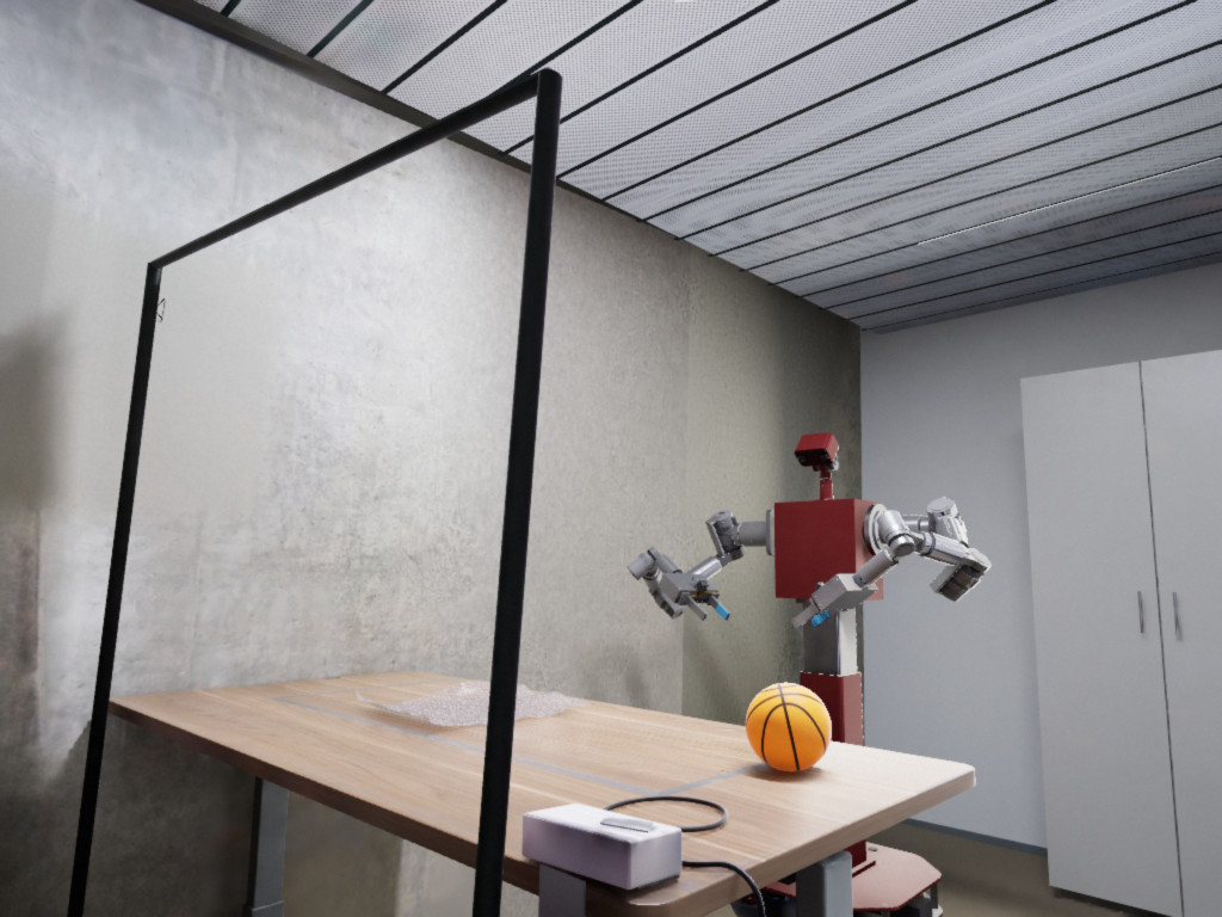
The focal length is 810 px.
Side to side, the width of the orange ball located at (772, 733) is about five inches.
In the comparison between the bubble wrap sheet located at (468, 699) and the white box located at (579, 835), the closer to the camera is the white box.
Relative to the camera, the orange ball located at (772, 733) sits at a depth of forty-four inches.
